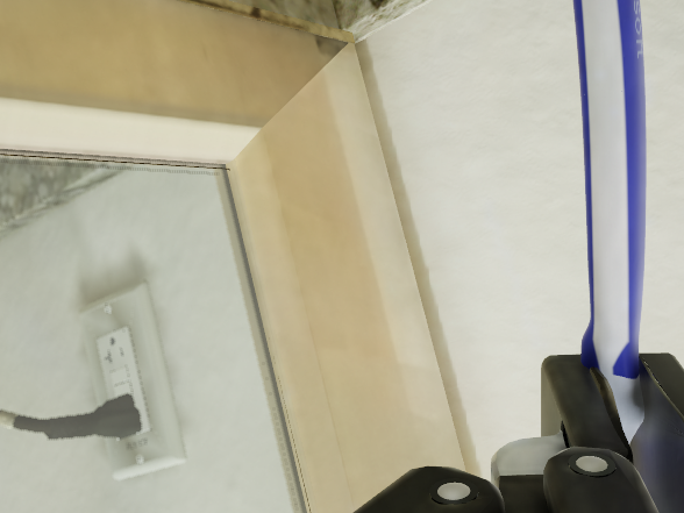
Query: I want the one farther from the camera, the point at x=570, y=436 or the point at x=335, y=272.
Result: point at x=335, y=272
Query: From the point at x=444, y=82, how far is the point at x=335, y=272? Answer in cm. No need to be exact.
Result: 11
Query: Is the point at x=474, y=503 or the point at x=380, y=436 the nearer one?
Result: point at x=474, y=503
Query: Compare the depth of the point at x=533, y=380 and the point at x=617, y=179. Which is farther?
Result: point at x=533, y=380
Query: Tell me the distance from the camera to the point at x=444, y=82. Answer in cm. No need to be exact.
Result: 46
